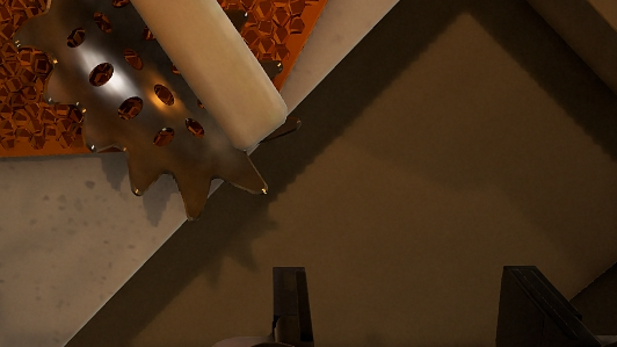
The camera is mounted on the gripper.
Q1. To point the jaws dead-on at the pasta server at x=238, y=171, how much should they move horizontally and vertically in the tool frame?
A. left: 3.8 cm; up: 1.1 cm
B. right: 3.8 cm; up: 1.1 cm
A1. A.

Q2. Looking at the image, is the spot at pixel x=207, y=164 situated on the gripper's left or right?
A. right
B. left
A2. B.

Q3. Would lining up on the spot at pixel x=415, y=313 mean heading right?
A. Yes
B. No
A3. A.

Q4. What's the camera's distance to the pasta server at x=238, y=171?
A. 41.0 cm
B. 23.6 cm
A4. B.

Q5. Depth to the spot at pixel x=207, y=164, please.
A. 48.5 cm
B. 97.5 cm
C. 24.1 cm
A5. C.

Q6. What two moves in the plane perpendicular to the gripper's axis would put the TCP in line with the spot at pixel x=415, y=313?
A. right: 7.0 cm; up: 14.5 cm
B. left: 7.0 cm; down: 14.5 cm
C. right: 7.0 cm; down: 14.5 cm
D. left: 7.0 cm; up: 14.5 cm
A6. C.

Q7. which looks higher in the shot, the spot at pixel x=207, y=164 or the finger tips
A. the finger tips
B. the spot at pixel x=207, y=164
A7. B.

